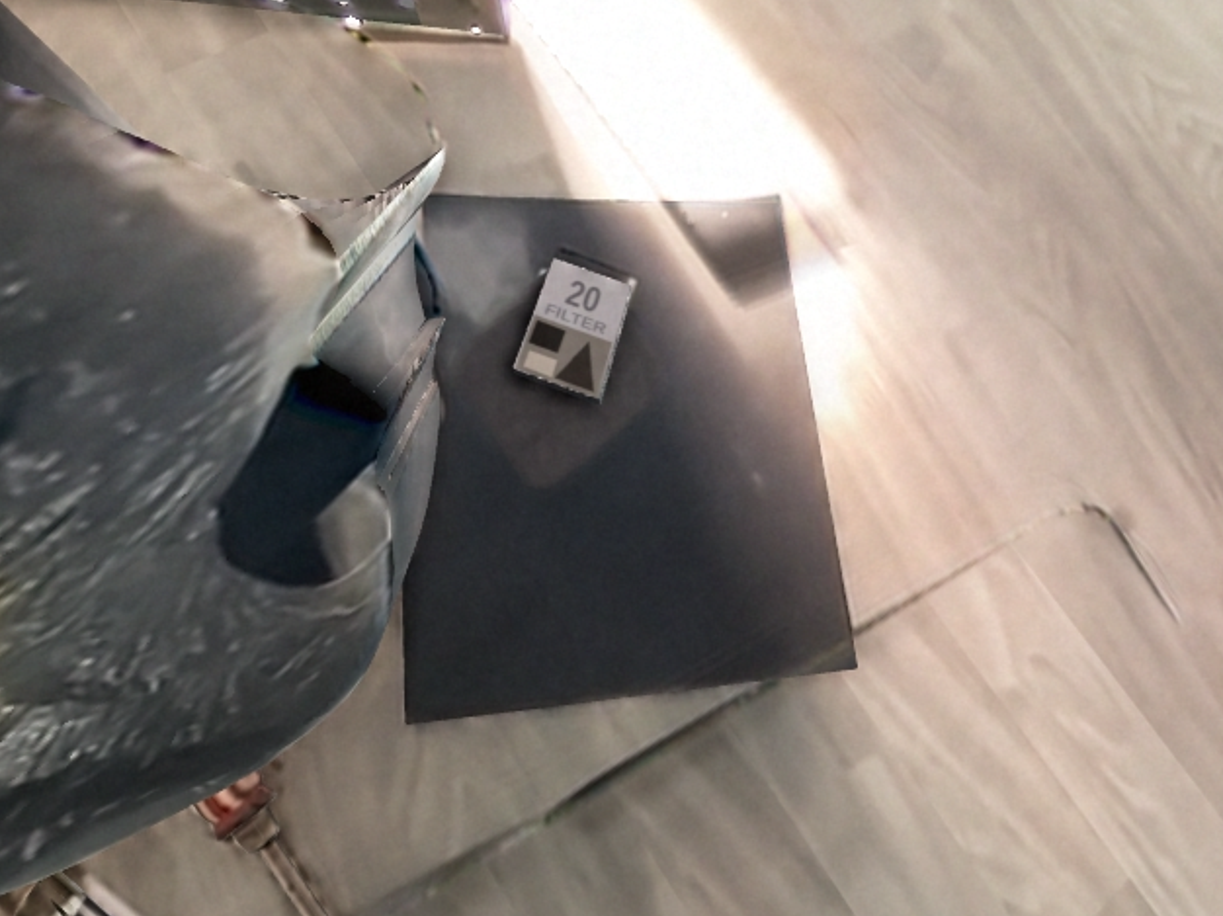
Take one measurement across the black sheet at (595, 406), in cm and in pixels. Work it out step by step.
True span ~ 28.4 cm
Opposite edges: (570, 199), (631, 697)
Span in the image = sqrt((631 - 570)**2 + (697 - 199)**2) = 502 px
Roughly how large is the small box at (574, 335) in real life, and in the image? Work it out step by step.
True span ~ 7.1 cm
Opposite edges: (555, 388), (597, 273)
Span in the image = sqrt((597 - 555)**2 + (388 - 273)**2) = 122 px
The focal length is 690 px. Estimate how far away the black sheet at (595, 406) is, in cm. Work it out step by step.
Depth = focal length * true span / span in the image = 690 * 28.4 / 502 = 39.0 cm
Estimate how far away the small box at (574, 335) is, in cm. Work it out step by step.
Depth = focal length * true span / span in the image = 690 * 7.1 / 122 = 40.2 cm
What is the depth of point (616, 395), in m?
0.40
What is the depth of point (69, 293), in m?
0.19
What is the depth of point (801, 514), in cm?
39.1
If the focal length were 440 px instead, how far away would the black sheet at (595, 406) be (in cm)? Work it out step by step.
Depth = focal length * true span / span in the image = 440 * 28.4 / 502 = 24.9 cm
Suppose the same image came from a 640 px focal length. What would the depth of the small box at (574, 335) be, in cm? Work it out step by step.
Depth = focal length * true span / span in the image = 640 * 7.1 / 122 = 37.2 cm
